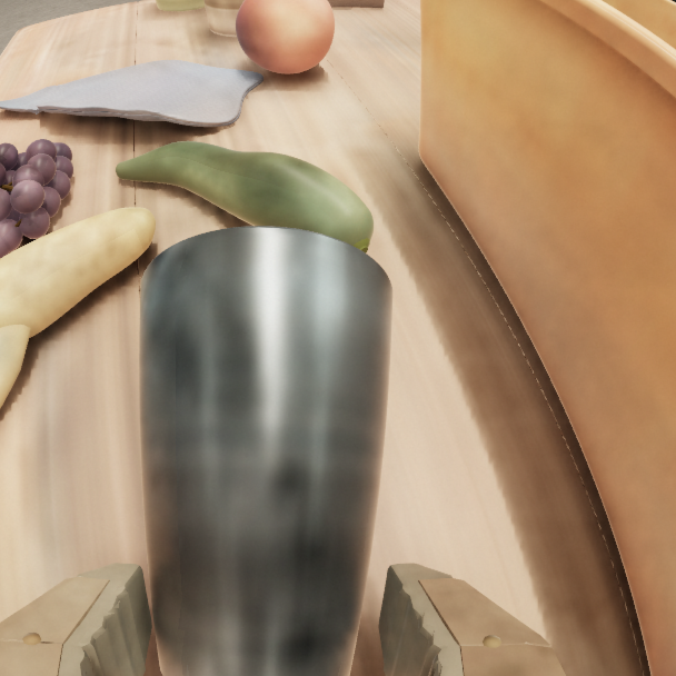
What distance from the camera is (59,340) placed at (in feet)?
0.512

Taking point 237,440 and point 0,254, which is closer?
point 237,440

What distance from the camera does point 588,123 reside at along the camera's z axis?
0.109m

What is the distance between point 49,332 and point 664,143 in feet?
0.710

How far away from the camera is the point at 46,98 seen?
0.240 m

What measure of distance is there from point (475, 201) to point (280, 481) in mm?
159

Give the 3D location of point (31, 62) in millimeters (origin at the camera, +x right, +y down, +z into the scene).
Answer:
(-268, -249, 285)

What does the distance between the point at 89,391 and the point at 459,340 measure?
0.480 ft

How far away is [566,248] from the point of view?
5.55 inches

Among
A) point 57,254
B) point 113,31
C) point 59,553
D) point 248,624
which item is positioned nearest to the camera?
point 248,624

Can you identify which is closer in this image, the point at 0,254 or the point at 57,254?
the point at 57,254

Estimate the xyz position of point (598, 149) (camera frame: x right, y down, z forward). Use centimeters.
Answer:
(7.8, -5.2, 11.0)

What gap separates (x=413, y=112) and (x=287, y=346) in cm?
24.7

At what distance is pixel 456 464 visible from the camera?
0.155 meters

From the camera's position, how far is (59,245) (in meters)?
0.145

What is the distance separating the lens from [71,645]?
0.166 ft

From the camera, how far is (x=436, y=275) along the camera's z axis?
0.200m
